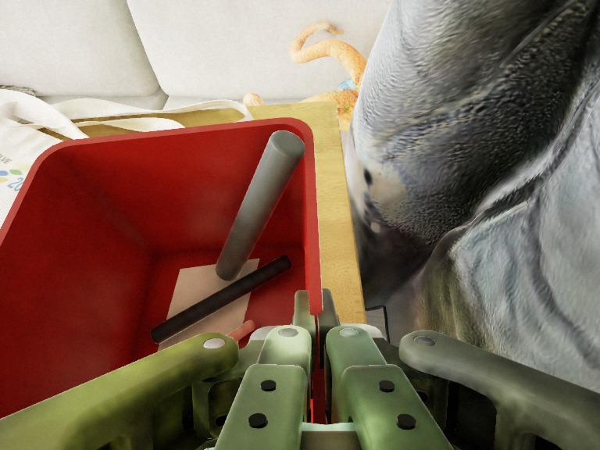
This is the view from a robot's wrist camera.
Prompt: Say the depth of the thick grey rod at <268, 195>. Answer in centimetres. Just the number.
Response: 15.9

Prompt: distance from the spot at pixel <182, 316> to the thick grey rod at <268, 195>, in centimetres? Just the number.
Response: 9.3

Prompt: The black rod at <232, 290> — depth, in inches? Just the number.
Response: 8.1

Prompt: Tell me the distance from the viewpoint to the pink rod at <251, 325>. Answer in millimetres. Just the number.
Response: 198

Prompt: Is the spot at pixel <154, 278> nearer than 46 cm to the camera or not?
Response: yes

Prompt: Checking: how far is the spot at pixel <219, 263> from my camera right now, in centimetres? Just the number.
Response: 20.8

